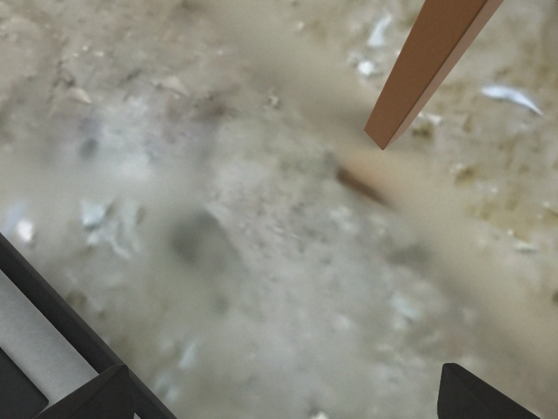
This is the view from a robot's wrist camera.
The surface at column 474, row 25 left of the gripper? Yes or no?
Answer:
No
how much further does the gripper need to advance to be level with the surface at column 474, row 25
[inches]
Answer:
15.0
